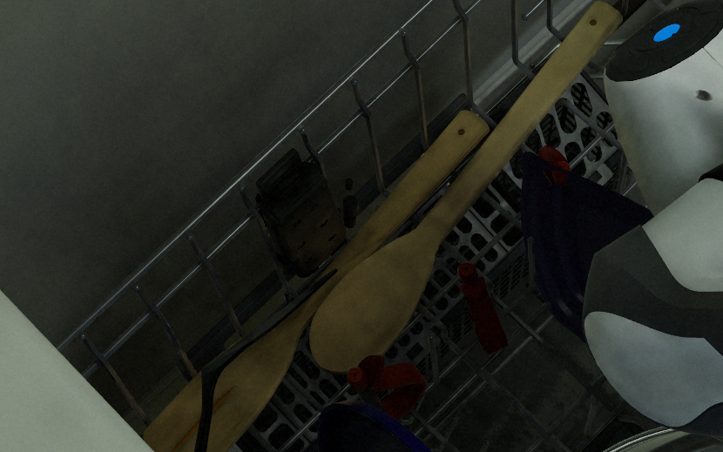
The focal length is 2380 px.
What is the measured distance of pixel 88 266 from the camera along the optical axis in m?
1.639

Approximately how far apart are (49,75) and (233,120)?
29.3 centimetres

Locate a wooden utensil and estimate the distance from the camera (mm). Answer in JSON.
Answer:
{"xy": [348, 327], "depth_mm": 1482}

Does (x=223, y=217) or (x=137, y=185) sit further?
(x=223, y=217)

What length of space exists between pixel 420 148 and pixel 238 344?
20.9 cm

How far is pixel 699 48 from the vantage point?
1.099 metres

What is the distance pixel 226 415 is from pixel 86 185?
17.9 centimetres

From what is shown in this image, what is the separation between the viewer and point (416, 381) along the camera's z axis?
1.423 m

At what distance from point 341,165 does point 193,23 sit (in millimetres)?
451

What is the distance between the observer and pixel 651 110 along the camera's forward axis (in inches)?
43.75

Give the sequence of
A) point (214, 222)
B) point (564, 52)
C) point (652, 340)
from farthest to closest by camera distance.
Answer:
point (214, 222) > point (564, 52) > point (652, 340)

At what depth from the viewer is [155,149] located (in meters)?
1.570

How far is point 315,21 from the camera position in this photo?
161.7 centimetres

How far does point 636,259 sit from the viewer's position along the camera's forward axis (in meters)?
1.047

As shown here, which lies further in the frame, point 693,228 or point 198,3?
point 198,3

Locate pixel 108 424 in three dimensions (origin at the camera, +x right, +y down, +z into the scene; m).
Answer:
(-0.115, 0.090, 1.085)

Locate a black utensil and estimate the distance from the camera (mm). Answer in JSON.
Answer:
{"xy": [208, 371], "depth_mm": 1439}

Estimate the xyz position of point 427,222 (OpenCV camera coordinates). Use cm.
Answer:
(4.1, -0.2, 150.0)

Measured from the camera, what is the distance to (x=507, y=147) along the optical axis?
1515mm
